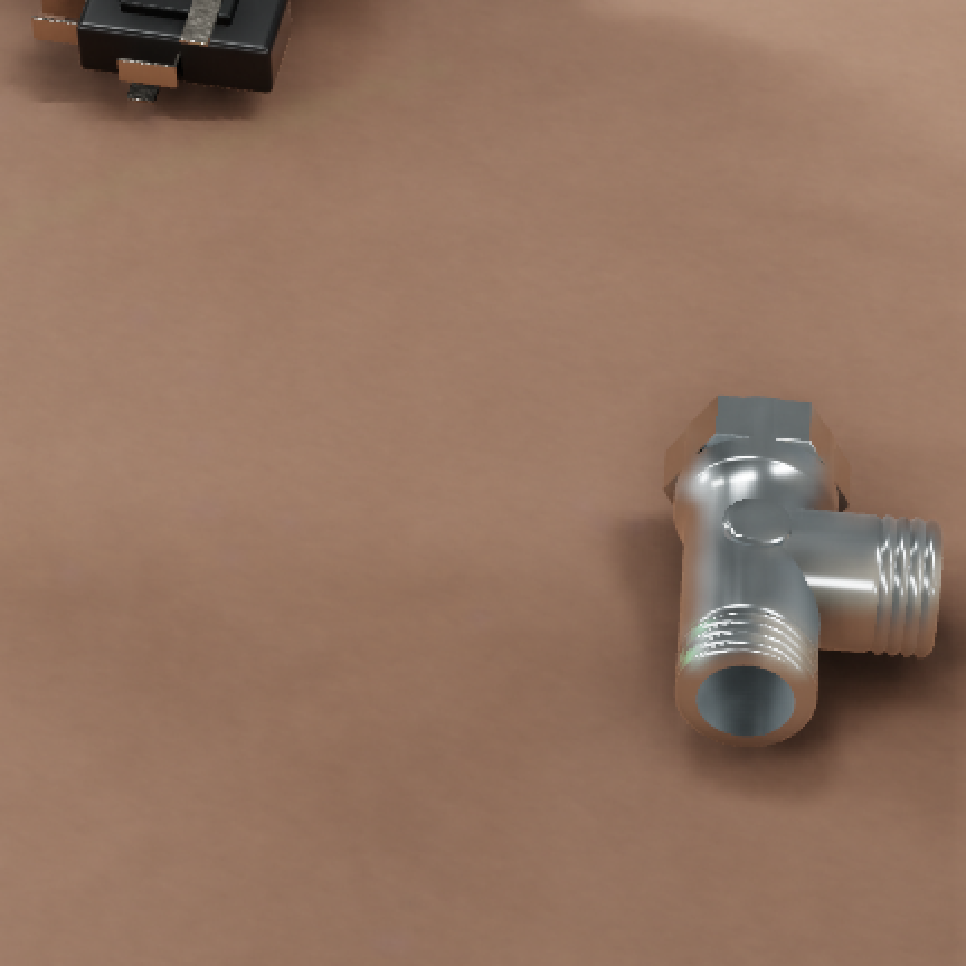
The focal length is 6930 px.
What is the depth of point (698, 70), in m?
1.153
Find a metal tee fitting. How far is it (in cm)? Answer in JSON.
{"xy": [736, 477], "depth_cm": 103.4}
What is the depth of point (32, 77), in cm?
115.6
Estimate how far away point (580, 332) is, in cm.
109.9
